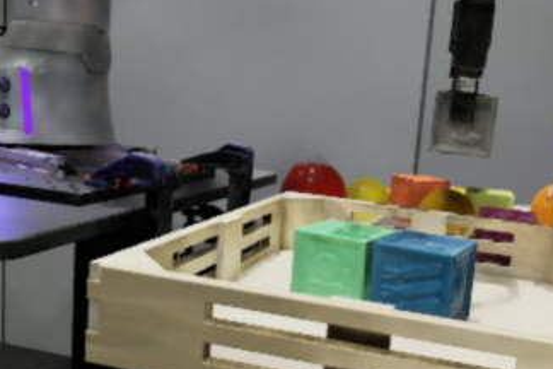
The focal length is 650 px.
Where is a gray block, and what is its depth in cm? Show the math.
Location: (478, 132)
Edges: (433, 120), (494, 127)
Size in pixels = √((494 − 433)² + (127 − 120)²) = 61 px
Real size ≈ 5.3 cm
Depth = focal length × real size / size in pixels = 650 × 5.3 / 61 = 56.5 cm
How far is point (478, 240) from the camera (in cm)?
56.8
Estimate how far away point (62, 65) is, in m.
0.748
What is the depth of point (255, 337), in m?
0.308
